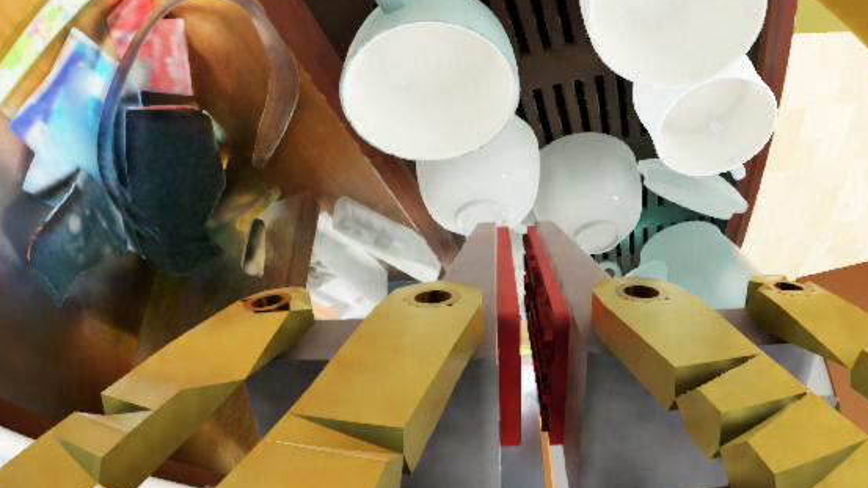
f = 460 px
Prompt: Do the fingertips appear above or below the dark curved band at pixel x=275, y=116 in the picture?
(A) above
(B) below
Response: (B)

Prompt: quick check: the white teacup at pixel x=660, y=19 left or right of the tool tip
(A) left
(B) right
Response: (B)

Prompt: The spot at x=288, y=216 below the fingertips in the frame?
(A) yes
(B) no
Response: (B)

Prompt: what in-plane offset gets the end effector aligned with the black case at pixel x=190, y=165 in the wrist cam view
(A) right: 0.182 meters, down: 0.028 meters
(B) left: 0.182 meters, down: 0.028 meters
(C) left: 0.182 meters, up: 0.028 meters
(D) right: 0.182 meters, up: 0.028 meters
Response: (C)

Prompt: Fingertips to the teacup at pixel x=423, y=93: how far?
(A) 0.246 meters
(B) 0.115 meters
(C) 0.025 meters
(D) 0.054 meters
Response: (B)

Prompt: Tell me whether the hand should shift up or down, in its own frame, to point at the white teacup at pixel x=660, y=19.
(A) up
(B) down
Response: (A)

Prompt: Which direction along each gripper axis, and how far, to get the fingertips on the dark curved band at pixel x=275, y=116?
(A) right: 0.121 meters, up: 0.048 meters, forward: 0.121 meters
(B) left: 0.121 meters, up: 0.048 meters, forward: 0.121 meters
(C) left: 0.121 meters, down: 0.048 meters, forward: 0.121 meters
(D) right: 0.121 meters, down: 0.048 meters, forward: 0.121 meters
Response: (B)

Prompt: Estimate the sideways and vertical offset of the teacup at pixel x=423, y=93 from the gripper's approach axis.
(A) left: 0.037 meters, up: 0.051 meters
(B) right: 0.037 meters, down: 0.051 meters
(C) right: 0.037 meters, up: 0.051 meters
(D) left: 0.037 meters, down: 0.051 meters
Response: (A)

